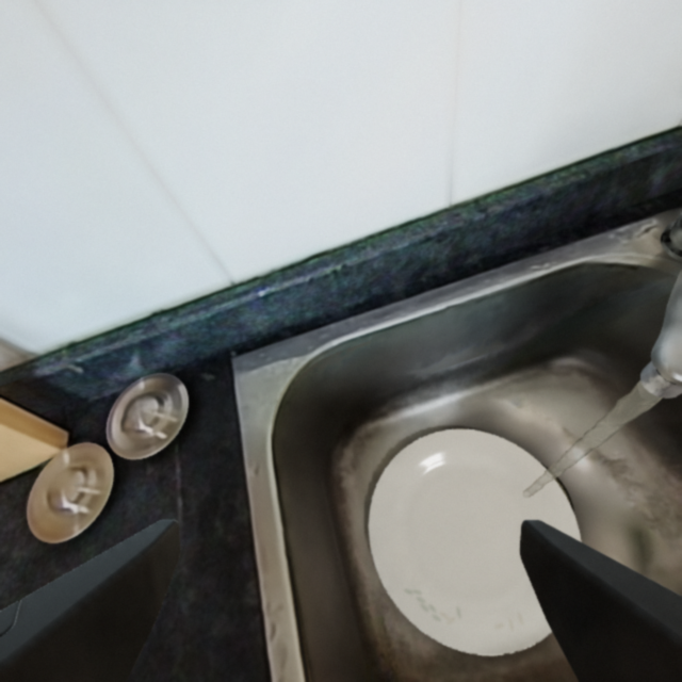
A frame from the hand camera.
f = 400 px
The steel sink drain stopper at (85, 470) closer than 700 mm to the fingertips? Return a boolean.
True
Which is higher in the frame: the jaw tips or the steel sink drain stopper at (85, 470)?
The steel sink drain stopper at (85, 470)
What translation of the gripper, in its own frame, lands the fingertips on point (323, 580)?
Left by 17 mm, down by 187 mm, forward by 208 mm
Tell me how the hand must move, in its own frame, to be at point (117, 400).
Left by 220 mm, down by 52 mm, forward by 281 mm
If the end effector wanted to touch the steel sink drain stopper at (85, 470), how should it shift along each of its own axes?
Left by 237 mm, down by 109 mm, forward by 249 mm
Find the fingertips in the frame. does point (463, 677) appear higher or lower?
Lower
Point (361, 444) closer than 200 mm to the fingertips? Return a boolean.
False
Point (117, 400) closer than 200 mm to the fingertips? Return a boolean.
False
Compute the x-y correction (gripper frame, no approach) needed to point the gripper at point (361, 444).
Right by 23 mm, down by 134 mm
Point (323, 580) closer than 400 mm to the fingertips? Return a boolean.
True
